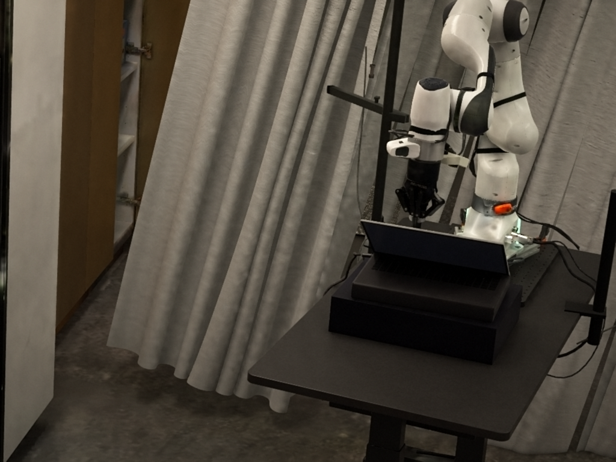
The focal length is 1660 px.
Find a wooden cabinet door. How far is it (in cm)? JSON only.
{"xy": [101, 46], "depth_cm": 552.4}
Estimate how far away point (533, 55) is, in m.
4.90
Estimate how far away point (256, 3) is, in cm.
486.9
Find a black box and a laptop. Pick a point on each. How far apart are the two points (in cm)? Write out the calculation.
Black box: at (444, 338), depth ≈ 385.4 cm
Laptop: at (390, 274), depth ≈ 395.9 cm
Gap in the image plane ≈ 19.0 cm
Depth gap = 395.9 - 385.4 = 10.5 cm
Total distance = √(gap in the image plane² + depth gap²) = √(19.0² + 10.5²) = 21.7 cm
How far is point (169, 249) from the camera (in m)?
5.06
